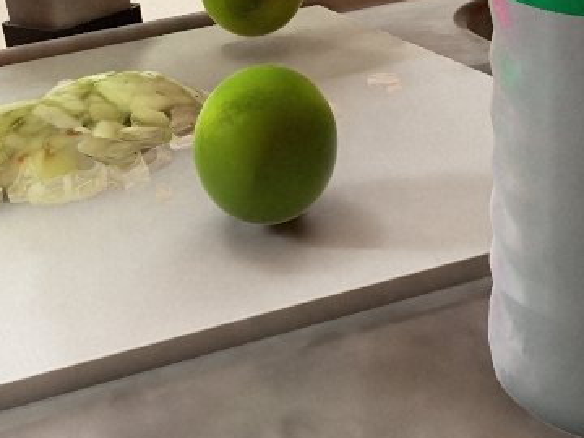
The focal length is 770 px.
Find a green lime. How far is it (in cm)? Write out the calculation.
Pixel: (245, 148)
Edges: (266, 65), (266, 225)
Apparent size = 225 - 65 = 160 px
Real size ≈ 5.4 cm
Distance from the camera = focal length × real size / apparent size = 770 × 5.4 / 160 = 26.0 cm
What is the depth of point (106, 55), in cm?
52.4
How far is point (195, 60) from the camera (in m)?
0.484
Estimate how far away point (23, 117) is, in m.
0.351
